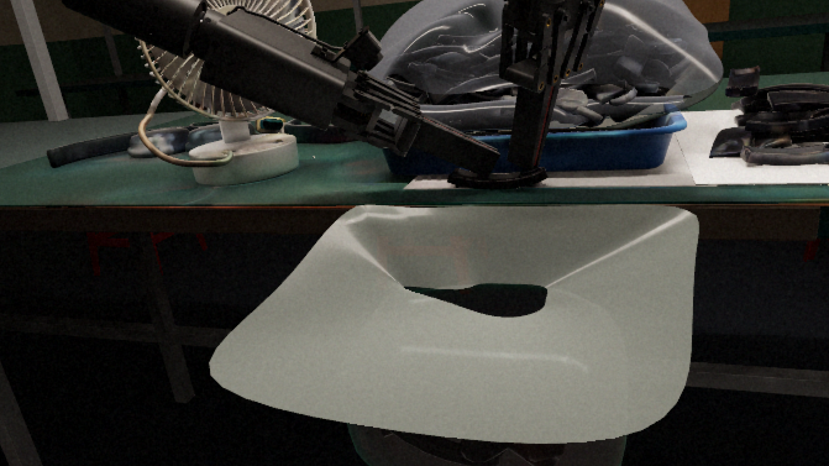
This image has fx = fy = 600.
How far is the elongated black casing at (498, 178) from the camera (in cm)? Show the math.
Physical span ≈ 8.1 cm
Edge pixels: (447, 179), (546, 178)
Span in pixels = √((546 - 447)² + (179 - 178)²) = 99 px
Depth = focal length × physical span / span in pixels = 600 × 8.1 / 99 = 49.1 cm
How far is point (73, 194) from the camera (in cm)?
64.1
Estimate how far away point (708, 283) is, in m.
1.910
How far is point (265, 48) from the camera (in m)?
0.408
